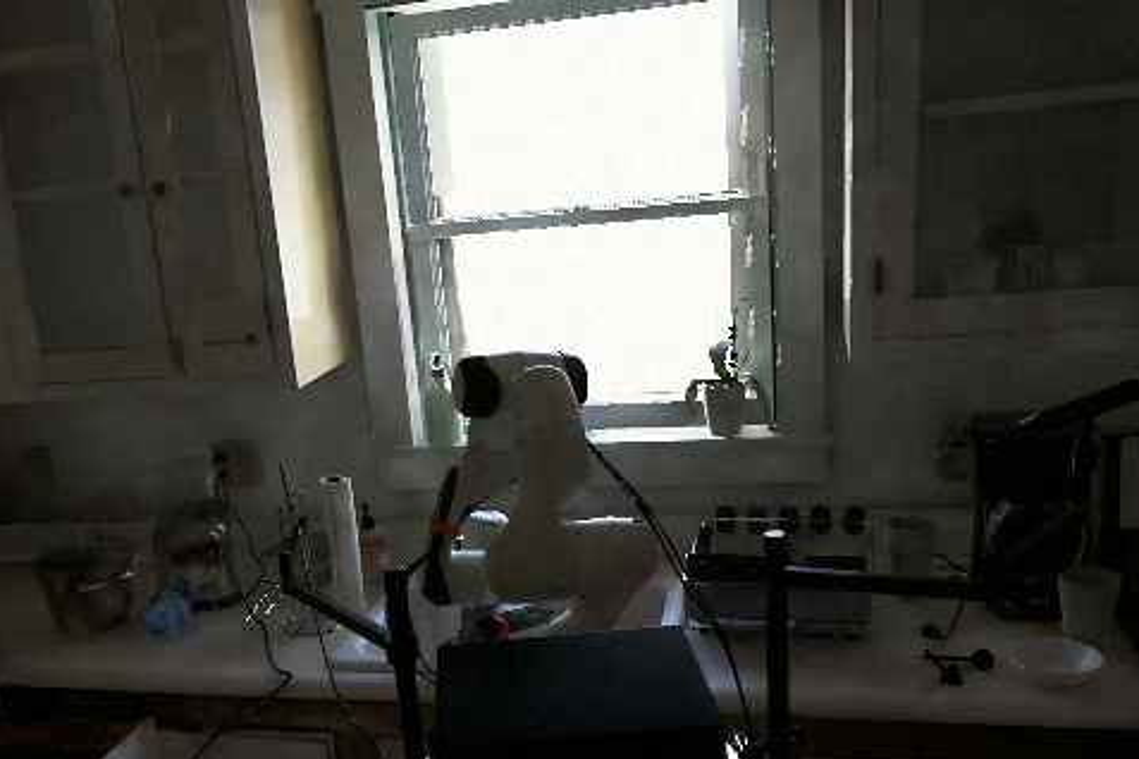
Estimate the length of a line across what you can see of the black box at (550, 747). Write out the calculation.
Real size ≈ 30.9 cm
Edges: (432, 756), (725, 734)
Apparent size = sqrt((725 - 432)^2 + (756 - 734)^2) = 294 px
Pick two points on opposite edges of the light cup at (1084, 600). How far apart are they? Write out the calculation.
Real size ≈ 12.6 cm
Edges: (1075, 641), (1092, 568)
Apparent size = sqrt((1092 - 1075)^2 + (641 - 568)^2) = 75 px
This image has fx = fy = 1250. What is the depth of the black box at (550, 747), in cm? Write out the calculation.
Depth = focal length * real size / apparent size = 1250 * 30.9 / 294 = 131.4 cm
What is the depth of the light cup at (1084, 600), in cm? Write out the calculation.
Depth = focal length * real size / apparent size = 1250 * 12.6 / 75 = 210.0 cm
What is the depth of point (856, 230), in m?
2.04
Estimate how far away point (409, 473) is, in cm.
272.8
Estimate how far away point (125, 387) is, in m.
2.51
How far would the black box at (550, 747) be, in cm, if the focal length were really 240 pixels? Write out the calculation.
Depth = focal length * real size / apparent size = 240 * 30.9 / 294 = 25.2 cm
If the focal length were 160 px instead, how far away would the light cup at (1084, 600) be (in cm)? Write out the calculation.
Depth = focal length * real size / apparent size = 160 * 12.6 / 75 = 26.9 cm
